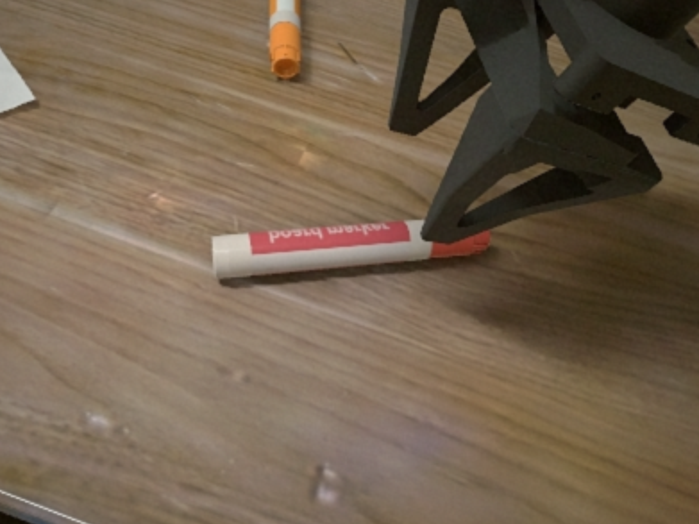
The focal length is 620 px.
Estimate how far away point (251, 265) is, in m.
0.26
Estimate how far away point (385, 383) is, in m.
0.25
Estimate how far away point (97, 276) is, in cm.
25.7
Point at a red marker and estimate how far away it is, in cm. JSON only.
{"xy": [315, 240], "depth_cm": 26.1}
